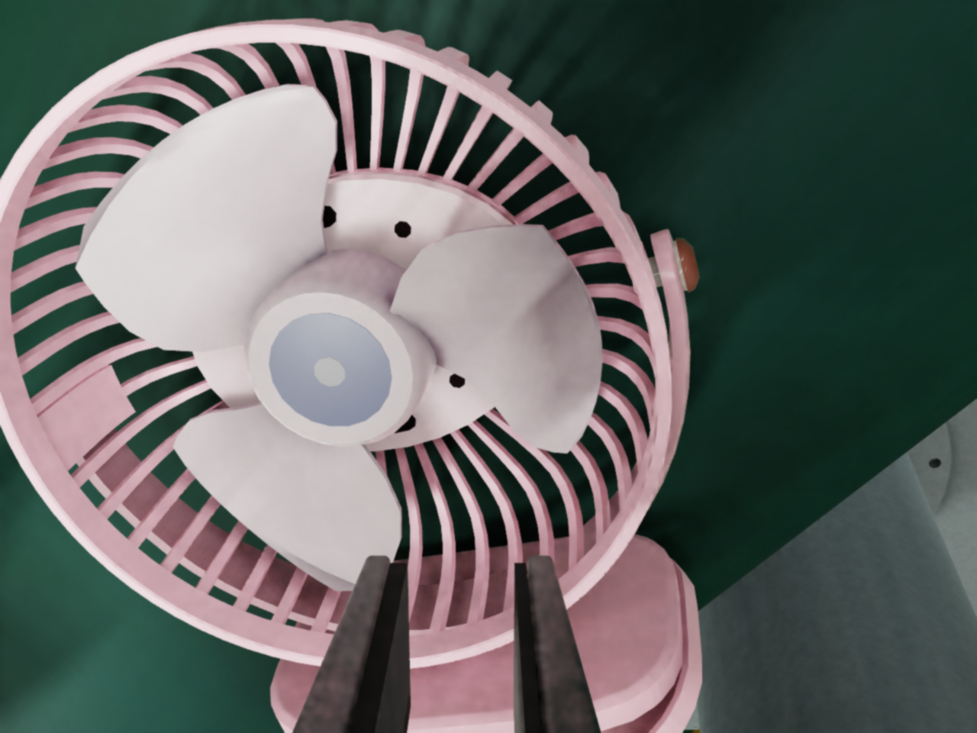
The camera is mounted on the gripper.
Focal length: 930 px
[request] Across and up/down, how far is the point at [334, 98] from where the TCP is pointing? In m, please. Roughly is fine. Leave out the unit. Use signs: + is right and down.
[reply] -0.04, -0.10
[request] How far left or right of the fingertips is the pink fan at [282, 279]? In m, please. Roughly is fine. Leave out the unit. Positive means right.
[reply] -0.04
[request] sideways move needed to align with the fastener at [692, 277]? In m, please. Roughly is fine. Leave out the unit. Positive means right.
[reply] +0.05
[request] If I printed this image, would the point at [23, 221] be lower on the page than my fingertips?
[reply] no
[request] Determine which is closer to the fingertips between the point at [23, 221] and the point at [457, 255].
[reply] point at [457, 255]
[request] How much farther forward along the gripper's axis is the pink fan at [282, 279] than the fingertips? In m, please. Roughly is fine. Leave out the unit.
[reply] 0.07
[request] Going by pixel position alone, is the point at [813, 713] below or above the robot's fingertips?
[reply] below
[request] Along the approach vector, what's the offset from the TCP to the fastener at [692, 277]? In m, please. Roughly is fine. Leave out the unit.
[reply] 0.05
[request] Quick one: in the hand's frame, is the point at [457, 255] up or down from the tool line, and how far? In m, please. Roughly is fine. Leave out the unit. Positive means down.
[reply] -0.06
